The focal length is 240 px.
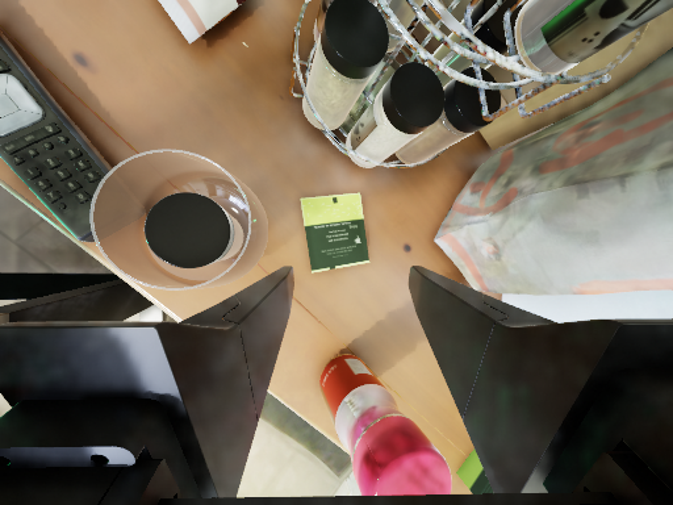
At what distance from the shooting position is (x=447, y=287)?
0.08 m

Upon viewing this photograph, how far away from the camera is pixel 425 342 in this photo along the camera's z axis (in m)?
0.29

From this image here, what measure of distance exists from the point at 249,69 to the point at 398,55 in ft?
0.54

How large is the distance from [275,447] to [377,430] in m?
1.29

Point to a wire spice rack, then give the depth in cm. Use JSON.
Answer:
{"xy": [435, 4], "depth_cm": 8.7}

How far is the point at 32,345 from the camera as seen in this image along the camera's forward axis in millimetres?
35

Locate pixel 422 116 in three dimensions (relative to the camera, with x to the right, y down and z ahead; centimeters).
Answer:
(5.8, -9.1, 16.3)

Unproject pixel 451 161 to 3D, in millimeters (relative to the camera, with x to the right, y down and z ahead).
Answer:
(140, -111, 295)

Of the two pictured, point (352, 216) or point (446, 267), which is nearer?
point (352, 216)

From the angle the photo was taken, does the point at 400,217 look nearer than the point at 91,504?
No

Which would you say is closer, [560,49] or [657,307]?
[560,49]

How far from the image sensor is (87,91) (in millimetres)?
194

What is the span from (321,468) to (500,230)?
1.46 metres

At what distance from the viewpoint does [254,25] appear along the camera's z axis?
8.98 inches

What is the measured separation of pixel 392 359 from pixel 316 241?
163mm

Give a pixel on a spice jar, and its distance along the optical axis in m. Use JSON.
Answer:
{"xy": [324, 90], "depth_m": 0.180}

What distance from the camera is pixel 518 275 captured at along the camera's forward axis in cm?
23.5

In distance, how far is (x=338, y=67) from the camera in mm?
155

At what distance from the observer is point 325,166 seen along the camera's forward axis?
25.1 centimetres

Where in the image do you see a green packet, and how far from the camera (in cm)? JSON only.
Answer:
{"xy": [343, 243], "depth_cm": 25.3}
